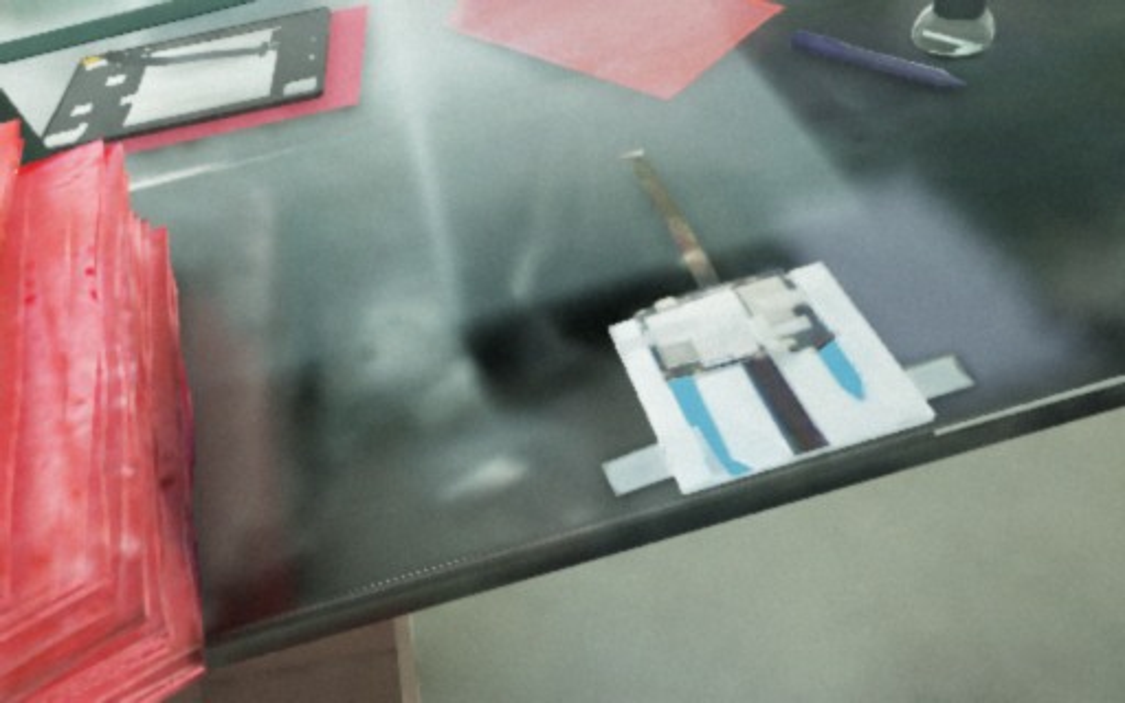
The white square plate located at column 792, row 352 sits sixteen inches from the camera.
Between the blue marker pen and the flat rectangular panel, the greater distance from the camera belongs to the flat rectangular panel.
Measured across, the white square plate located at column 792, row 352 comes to five inches.
